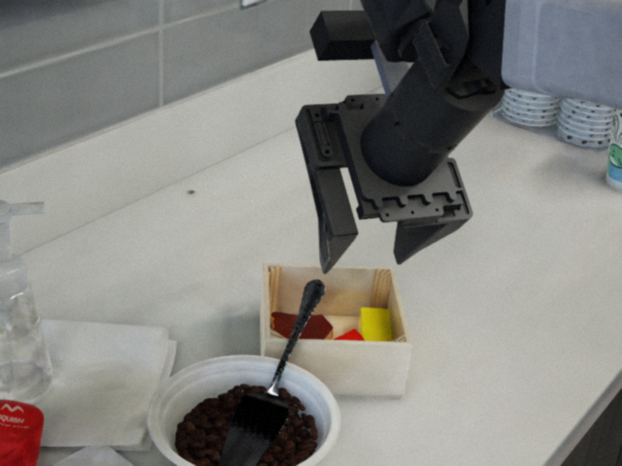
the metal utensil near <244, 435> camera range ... 81.2 centimeters
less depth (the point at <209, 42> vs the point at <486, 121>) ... the point at <209, 42>
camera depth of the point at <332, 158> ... 70.1 centimeters
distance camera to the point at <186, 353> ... 95.3 centimeters
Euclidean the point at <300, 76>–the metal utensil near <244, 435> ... 71.7 centimeters
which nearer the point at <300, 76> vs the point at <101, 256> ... the point at <101, 256>
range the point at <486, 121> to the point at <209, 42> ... 48.7 centimeters
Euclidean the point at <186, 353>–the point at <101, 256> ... 20.5 centimeters
